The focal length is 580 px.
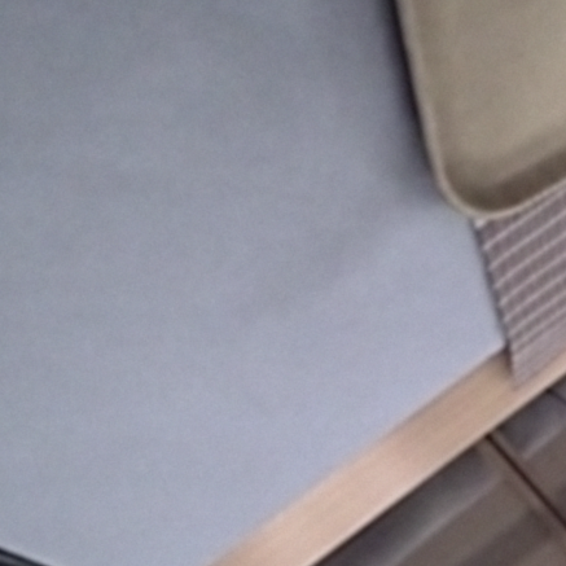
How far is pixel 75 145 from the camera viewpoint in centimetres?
16.5

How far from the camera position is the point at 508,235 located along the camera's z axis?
0.238m

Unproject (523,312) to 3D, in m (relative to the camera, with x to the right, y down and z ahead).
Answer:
(0.122, 0.015, 0.271)

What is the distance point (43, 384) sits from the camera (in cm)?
19.8

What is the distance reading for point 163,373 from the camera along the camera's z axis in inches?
8.38

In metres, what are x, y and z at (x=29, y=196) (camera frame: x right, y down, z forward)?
(-0.061, -0.021, 0.168)

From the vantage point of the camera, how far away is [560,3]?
18.3 cm

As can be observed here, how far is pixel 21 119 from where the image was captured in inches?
6.22

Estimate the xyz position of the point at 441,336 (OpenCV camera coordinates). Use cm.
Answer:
(7.6, 2.5, 26.0)

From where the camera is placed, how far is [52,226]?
174 mm

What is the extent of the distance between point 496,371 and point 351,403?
12.1 centimetres

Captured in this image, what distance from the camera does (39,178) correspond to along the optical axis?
16.6cm

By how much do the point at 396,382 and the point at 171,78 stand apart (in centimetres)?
16.4

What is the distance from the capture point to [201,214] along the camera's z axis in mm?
187

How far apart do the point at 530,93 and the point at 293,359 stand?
5.25 inches

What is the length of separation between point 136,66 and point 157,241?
4.9 cm
